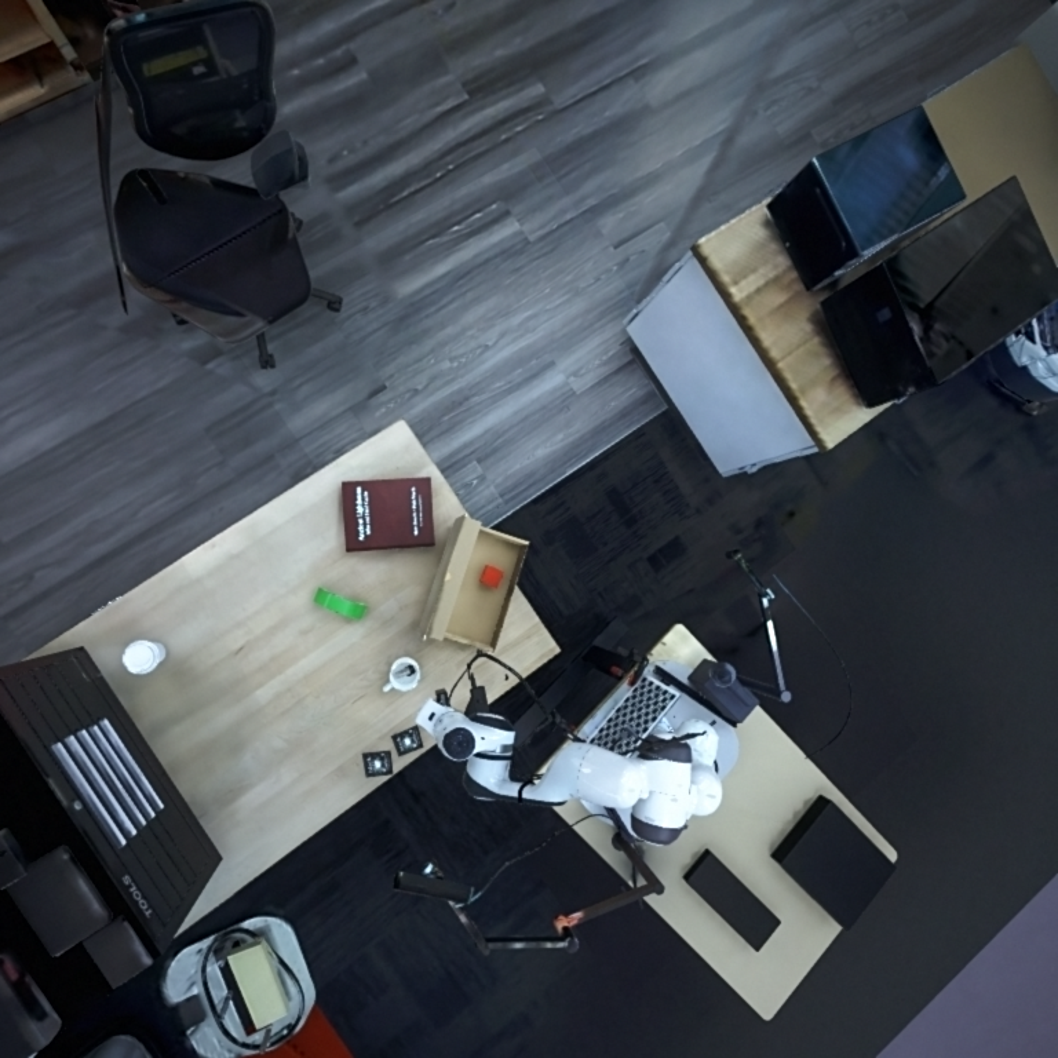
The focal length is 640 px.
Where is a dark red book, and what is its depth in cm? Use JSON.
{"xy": [382, 502], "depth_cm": 176.9}
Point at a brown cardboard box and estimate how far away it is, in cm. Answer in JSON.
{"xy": [449, 602], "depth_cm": 154.1}
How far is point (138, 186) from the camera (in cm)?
206.9
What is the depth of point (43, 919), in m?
1.21
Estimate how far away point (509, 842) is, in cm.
267.3
